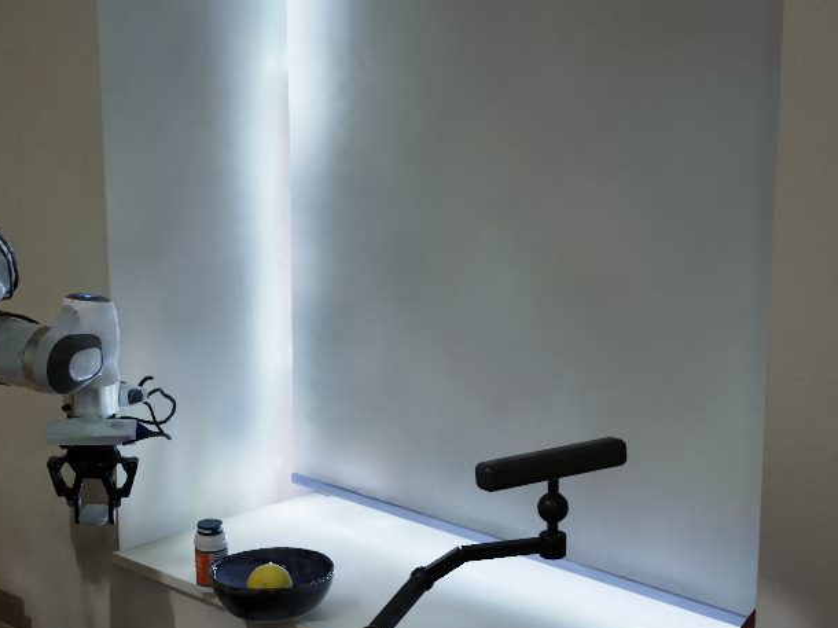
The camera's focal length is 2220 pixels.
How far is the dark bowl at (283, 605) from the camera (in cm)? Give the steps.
Real size ≈ 17.4 cm
Edges: (211, 584), (331, 584)
Size in the image = 331 - 211 = 120 px
Distance from the camera = focal length · real size / size in the image = 2220 · 17.4 / 120 = 321.9 cm
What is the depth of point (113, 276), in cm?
341.7
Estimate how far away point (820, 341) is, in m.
2.470
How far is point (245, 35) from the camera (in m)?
3.506
